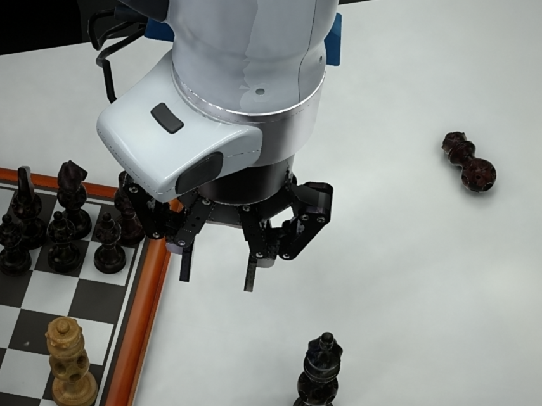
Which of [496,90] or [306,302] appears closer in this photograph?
[306,302]

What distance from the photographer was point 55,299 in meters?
1.056

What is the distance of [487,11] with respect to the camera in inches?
52.33

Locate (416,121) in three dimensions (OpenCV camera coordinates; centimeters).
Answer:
(14.1, -7.9, 122.9)

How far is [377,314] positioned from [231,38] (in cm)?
48.3

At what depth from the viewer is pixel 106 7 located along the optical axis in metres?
2.333

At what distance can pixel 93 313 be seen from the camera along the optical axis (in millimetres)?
1050

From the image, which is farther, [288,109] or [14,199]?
[14,199]

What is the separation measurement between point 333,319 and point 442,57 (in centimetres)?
33.8

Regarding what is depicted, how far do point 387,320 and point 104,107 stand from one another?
0.344 metres

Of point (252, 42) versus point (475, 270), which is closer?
point (252, 42)

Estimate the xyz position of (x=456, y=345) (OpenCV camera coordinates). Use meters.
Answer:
(0.157, 0.121, 1.077)

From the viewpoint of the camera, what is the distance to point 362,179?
1180mm

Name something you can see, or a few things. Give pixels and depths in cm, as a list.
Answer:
- black knight (75,192): 105.0 cm
- black pawn (111,261): 107.0 cm

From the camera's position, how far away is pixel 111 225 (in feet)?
3.403

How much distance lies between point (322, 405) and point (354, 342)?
10.6 cm

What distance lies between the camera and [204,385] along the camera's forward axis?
1.038m

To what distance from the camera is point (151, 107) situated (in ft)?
2.353
